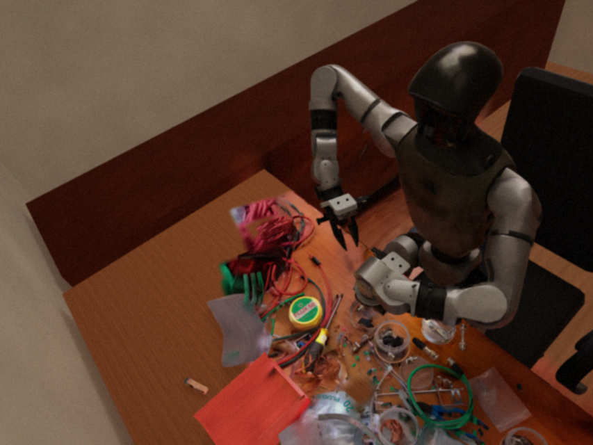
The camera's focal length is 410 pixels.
Of the screwdriver near (318, 345) and the point at (295, 437), the one farther from the camera is the screwdriver near (318, 345).
Along the camera's viewing axis, the clear zip bag near (507, 406) is 28.9 inches out.
Measured point to point, the translucent grey bag near (233, 322) and the clear zip bag near (507, 406) are 22.1 inches apart.
The depth gap between the point at (425, 105) and the farther red bin near (252, 395) is 7.8 inches.
From where the picture was taken, the translucent grey bag near (233, 322) is about 35.0 inches away.
